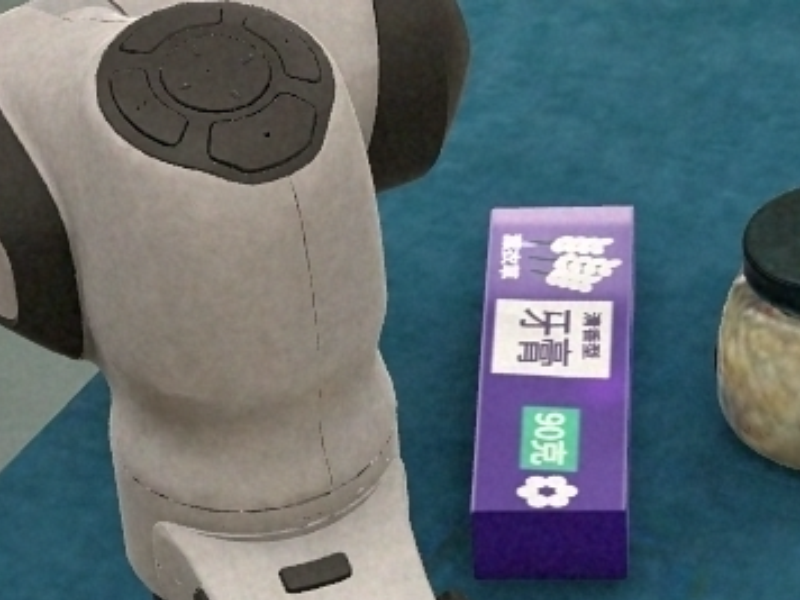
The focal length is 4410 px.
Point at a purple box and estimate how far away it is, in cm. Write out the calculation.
Position in the image: (549, 311)
Opposite edges: (479, 391), (631, 395)
Apparent size = √((631 − 479)² + (395 − 391)²) = 152 px
Real size ≈ 5.9 cm
Distance = focal length × real size ÷ apparent size = 4410 × 5.9 ÷ 152 = 171.2 cm
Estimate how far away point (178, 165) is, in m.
1.247
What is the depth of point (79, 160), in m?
1.276
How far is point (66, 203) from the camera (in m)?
1.298
